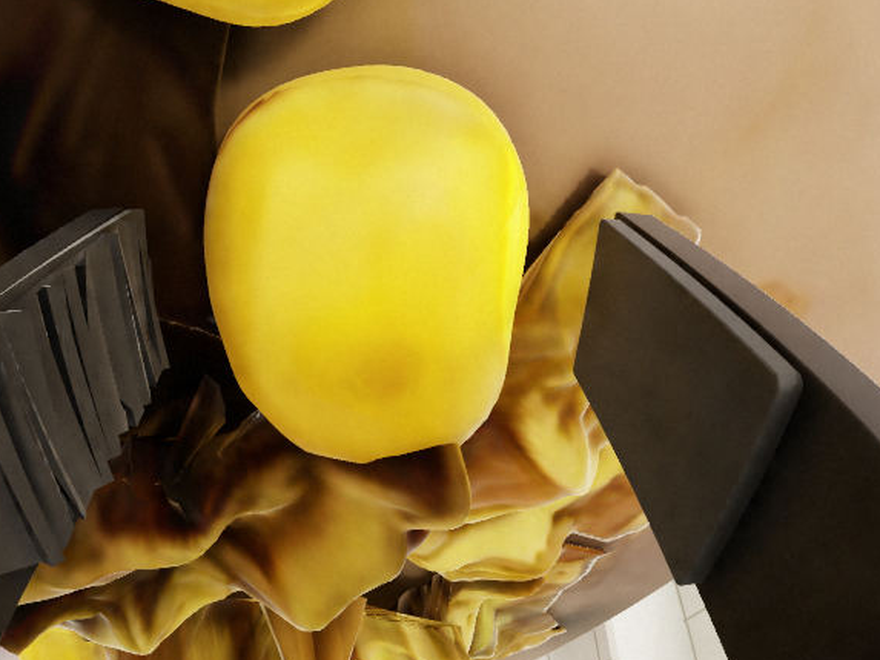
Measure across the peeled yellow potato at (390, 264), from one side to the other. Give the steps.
Real span ≈ 4.7 cm
Opposite edges: (206, 264), (523, 264)
Span in pixels = 523 - 206 = 317 px
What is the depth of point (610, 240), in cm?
7.2
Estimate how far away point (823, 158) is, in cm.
9.1
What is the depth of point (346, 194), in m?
0.067
